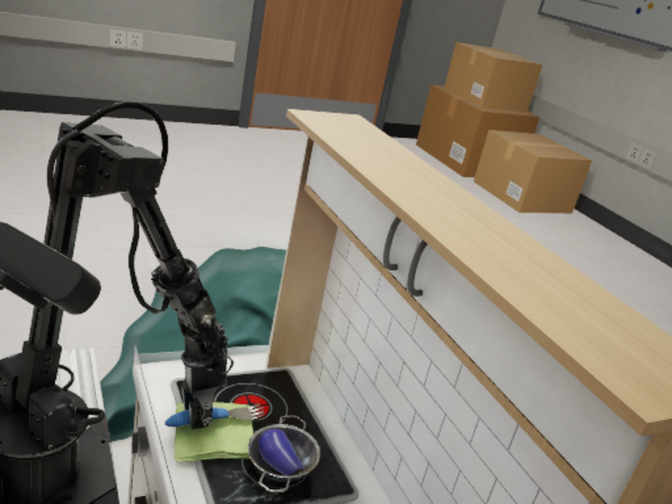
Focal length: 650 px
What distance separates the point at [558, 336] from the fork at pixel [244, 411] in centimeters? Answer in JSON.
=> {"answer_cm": 56.7}
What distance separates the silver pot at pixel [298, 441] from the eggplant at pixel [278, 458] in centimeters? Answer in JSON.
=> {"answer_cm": 5.8}
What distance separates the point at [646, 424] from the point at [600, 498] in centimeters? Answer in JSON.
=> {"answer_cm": 10.8}
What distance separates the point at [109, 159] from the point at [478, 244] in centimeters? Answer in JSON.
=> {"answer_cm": 32.7}
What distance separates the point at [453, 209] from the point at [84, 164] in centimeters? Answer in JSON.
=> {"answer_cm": 34.4}
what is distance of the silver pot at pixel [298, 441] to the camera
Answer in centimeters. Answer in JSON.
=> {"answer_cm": 88.3}
